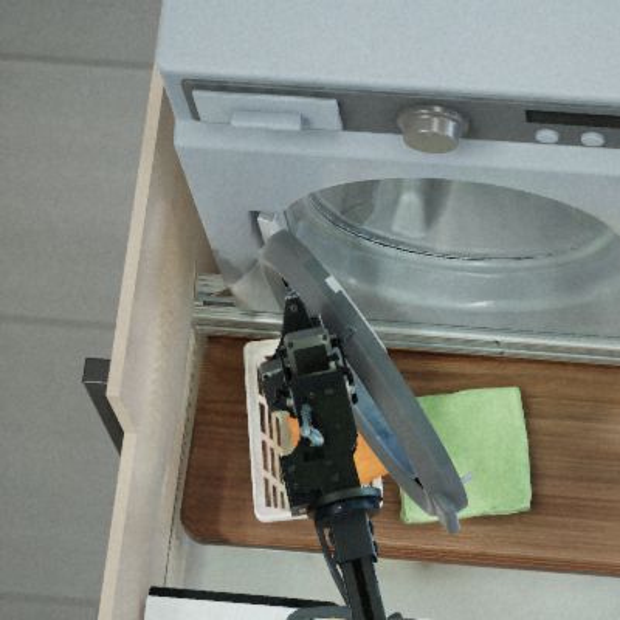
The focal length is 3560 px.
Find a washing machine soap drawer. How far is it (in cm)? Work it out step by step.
Pixel: (310, 109)
Edges: (196, 106), (340, 116)
Apparent size = √((340 - 196)² + (116 - 106)²) = 144 px
Real size ≈ 10.1 cm
Depth = focal length · real size / apparent size = 3560 · 10.1 / 144 = 249.7 cm
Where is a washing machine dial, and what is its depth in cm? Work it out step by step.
Pixel: (447, 134)
Edges: (401, 129), (467, 129)
Apparent size = 467 - 401 = 66 px
Real size ≈ 4.6 cm
Depth = focal length · real size / apparent size = 3560 · 4.6 / 66 = 248.1 cm
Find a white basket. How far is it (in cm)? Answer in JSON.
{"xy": [253, 397], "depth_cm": 279.0}
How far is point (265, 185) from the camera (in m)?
2.570
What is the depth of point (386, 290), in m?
2.770
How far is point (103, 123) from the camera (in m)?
3.887
